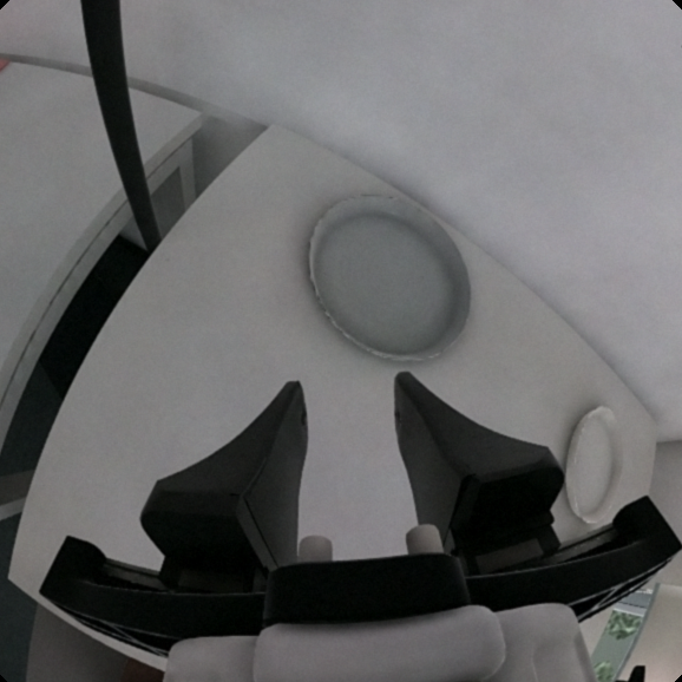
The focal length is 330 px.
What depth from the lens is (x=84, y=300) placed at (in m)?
0.799

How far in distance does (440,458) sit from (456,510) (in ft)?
0.040

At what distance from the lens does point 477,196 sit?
333 mm

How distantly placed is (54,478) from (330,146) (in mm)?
460

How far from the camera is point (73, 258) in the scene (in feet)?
0.812

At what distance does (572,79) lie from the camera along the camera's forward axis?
0.536 ft

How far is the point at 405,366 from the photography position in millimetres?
321

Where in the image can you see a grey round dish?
(419,294)

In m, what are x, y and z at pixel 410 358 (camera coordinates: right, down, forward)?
(0.065, 0.016, 0.303)

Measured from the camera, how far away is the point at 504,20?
0.149 meters

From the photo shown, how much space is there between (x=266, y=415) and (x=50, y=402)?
112.5cm

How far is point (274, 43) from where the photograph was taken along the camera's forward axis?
24.1 cm

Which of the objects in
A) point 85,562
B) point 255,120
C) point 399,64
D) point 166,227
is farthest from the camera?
point 166,227

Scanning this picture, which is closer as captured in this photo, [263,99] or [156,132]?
[156,132]

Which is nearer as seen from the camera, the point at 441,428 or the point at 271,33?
the point at 441,428

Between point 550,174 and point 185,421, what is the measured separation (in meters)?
0.417

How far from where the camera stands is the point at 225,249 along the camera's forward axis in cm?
29.0

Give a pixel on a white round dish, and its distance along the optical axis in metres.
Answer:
(595, 487), 0.380 metres

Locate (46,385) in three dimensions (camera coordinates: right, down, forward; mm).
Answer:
(-943, 141, 747)
